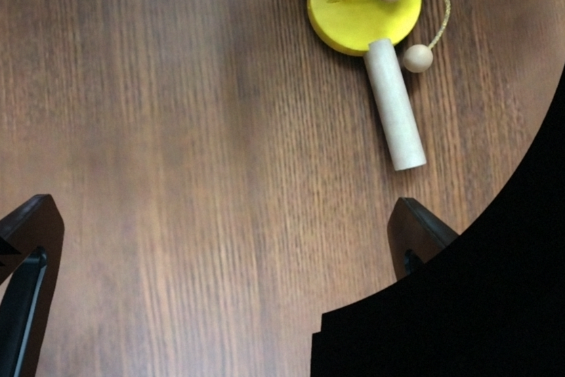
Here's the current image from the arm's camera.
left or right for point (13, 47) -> left
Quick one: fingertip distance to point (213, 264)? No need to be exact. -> 0.08 metres
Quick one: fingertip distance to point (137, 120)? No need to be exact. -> 0.09 metres
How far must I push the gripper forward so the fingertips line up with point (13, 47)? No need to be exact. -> 0.09 metres
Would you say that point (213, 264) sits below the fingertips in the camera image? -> yes
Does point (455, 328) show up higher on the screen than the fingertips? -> no
